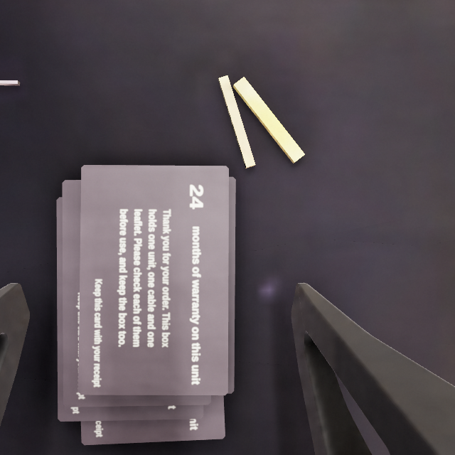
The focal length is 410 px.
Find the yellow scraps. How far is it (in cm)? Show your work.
Pixel: (242, 87)
Edges: (238, 81), (299, 159)
Size in the image = √((299 − 238)² + (159 − 81)²) = 99 px
True size ≈ 3.8 cm
Depth = focal length × true size / size in the image = 410 × 3.8 / 99 = 15.7 cm
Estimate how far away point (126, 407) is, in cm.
14.7
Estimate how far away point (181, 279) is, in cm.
14.4
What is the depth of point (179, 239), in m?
0.14
